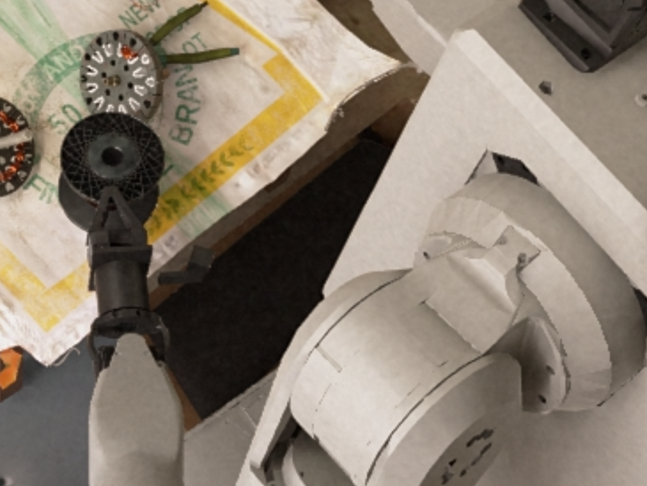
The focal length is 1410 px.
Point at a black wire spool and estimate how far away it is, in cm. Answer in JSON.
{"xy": [91, 146], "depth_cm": 162.1}
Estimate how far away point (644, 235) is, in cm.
79.7
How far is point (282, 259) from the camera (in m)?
1.906
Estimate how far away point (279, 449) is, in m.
0.909
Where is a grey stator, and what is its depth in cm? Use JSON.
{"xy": [126, 87], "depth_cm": 171.5}
